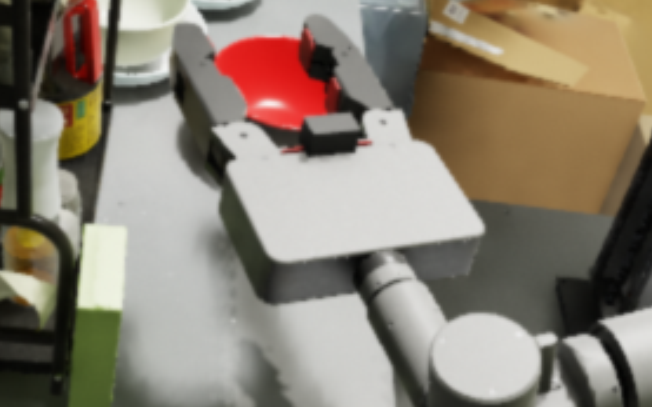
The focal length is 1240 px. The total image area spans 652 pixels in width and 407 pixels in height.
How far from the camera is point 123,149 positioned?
1.295 metres

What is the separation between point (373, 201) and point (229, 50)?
17.47 inches

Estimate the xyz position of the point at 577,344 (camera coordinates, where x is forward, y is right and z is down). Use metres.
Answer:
(0.773, 0.156, 0.087)

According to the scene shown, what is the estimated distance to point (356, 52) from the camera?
3.537ft

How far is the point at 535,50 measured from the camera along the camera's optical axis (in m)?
2.243

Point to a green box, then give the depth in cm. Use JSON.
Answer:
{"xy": [90, 332], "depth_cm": 92.5}

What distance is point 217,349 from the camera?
1115 millimetres

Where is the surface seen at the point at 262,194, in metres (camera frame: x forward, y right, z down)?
(0.911, -0.047, -0.007)

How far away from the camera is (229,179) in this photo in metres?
0.919

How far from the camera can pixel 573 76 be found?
2.249 metres

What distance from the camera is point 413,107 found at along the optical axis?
223.9cm

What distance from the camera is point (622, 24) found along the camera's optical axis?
2594 millimetres

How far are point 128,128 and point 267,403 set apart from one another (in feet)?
1.268
